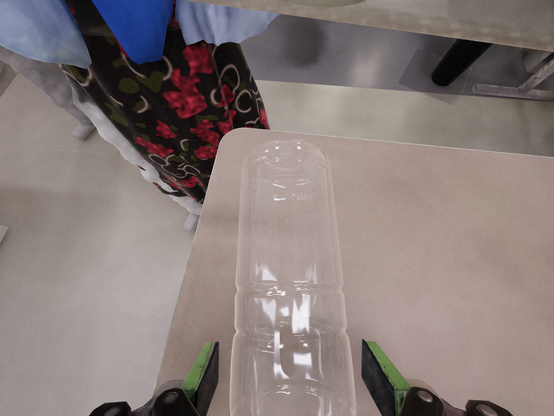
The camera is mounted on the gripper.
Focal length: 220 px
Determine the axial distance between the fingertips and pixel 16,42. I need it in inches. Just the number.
1.8
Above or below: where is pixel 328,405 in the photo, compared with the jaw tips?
below
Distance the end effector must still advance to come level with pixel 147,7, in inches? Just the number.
2.7
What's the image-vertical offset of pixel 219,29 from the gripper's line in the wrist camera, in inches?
up: 12.7
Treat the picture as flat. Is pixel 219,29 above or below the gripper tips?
above
